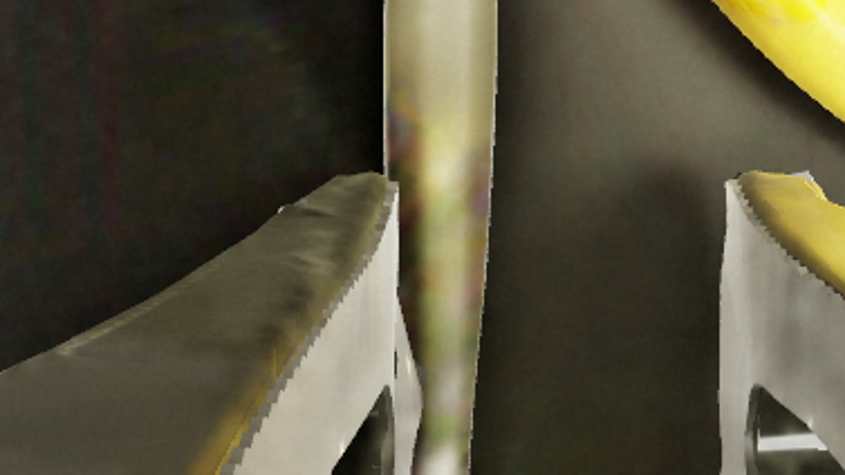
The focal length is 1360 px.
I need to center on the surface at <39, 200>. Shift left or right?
left

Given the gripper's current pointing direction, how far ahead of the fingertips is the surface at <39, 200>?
1.1 cm

